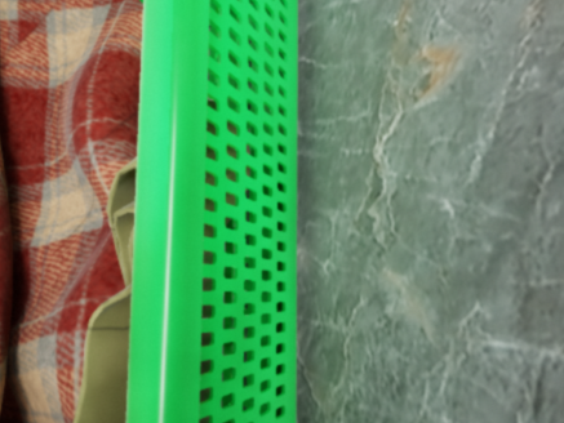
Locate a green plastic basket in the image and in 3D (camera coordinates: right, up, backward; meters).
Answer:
[160, 280], at (-0.024, -0.013, -0.086)

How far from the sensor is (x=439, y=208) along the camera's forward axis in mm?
158

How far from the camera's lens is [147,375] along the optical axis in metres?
0.084

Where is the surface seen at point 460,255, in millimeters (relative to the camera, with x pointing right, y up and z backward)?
(54, -14, -153)

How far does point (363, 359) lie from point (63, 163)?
0.153 meters

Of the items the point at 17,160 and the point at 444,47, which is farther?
the point at 17,160

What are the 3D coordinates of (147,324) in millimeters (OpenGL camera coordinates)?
(-26, -22, -85)

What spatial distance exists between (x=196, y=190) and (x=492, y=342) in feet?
0.336

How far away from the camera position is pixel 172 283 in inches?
3.41

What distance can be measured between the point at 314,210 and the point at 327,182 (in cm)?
1.2

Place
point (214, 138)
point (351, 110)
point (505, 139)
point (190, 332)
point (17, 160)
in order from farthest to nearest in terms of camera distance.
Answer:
point (17, 160) > point (351, 110) > point (505, 139) > point (214, 138) > point (190, 332)

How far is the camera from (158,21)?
9.6 centimetres

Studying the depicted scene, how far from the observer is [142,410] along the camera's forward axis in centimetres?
8.3

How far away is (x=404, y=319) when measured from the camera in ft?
0.523

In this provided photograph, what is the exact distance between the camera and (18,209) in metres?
0.201

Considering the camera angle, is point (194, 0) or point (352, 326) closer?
point (194, 0)

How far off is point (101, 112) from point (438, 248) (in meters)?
0.136

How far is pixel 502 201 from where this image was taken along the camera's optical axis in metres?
0.148
